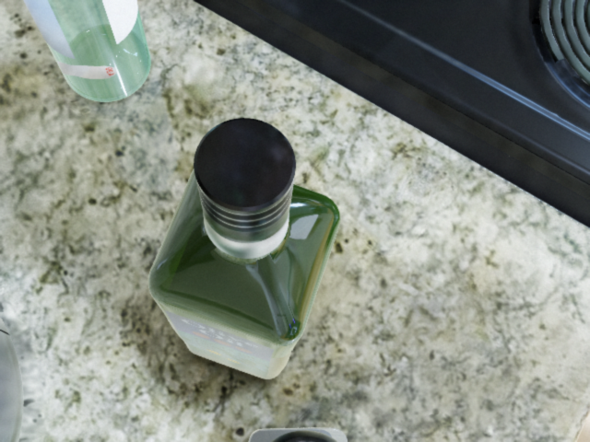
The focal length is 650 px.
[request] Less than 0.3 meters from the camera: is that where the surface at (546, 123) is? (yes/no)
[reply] no
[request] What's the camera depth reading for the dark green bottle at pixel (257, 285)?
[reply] about 0.26 meters
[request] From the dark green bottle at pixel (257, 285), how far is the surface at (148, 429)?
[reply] about 0.26 meters
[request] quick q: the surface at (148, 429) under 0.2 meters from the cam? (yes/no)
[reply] no
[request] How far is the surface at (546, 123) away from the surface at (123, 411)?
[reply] about 0.38 meters
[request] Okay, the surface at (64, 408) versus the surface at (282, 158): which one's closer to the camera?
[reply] the surface at (282, 158)
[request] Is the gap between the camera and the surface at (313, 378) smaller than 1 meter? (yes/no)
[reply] yes
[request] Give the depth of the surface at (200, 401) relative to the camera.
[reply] about 0.47 meters
